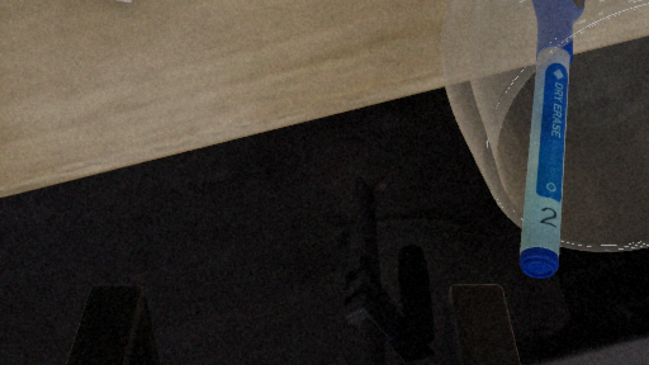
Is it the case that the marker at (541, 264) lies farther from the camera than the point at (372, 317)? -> no
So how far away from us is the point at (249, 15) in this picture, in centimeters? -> 31.3cm
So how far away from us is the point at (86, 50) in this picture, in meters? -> 0.322m
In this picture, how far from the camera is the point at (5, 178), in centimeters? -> 36.5cm
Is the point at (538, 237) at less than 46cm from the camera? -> yes
